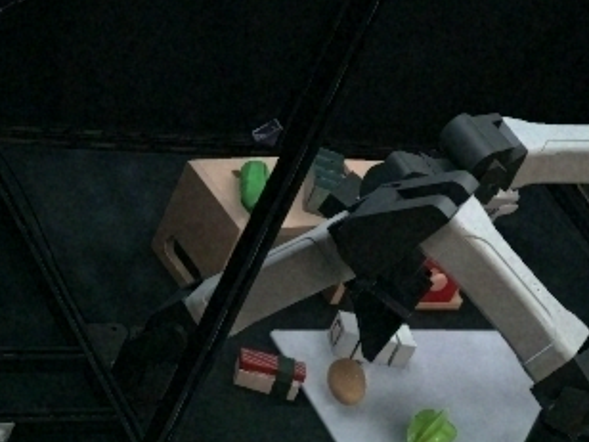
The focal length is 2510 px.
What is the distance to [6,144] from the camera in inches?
116.00

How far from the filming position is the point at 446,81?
3.238 metres

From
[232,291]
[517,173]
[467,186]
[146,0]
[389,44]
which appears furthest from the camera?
[389,44]

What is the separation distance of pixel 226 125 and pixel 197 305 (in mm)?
599

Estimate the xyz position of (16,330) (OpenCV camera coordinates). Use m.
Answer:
(-0.296, 0.116, 2.681)

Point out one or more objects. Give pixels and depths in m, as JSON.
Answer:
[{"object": "light green toy vegetable", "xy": [436, 431], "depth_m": 2.753}]

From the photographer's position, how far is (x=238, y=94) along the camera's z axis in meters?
3.091

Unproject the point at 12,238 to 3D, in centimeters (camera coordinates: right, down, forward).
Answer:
(-31.4, 1.9, 280.6)

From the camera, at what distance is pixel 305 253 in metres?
2.494

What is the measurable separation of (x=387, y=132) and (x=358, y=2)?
129.3cm

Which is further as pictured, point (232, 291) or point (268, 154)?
point (268, 154)

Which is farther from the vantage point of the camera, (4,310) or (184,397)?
(4,310)

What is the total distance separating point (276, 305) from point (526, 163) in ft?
1.085

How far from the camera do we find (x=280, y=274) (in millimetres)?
2518

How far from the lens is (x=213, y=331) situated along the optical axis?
2.138m

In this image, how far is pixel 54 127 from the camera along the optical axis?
2984mm

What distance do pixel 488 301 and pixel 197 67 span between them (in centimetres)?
72.0

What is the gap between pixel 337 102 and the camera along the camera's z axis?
201.5 cm
